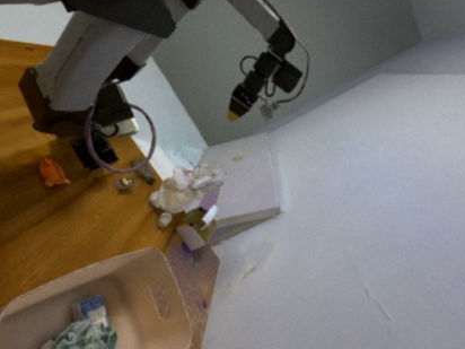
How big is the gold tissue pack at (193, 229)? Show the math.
Real size ≈ 11.4 cm
Edge pixels: (181, 237), (214, 217)
Size in pixels = √((214 - 181)² + (237 - 217)²) = 39 px
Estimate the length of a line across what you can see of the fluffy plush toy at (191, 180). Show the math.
Real size ≈ 21.6 cm
Edge pixels: (155, 206), (218, 161)
Size in pixels = √((218 - 155)² + (206 - 161)²) = 77 px
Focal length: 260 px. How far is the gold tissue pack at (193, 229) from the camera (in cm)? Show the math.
Distance = focal length · real size / size in pixels = 260 · 11.4 / 39 = 76.0 cm
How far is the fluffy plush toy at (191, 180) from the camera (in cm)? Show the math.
Distance = focal length · real size / size in pixels = 260 · 21.6 / 77 = 72.9 cm
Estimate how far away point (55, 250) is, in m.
0.445
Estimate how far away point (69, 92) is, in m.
0.340
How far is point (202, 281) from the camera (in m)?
0.793
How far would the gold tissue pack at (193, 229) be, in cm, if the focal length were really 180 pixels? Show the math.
Distance = focal length · real size / size in pixels = 180 · 11.4 / 39 = 52.6 cm
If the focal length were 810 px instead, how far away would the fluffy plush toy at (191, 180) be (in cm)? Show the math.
Distance = focal length · real size / size in pixels = 810 · 21.6 / 77 = 227.2 cm
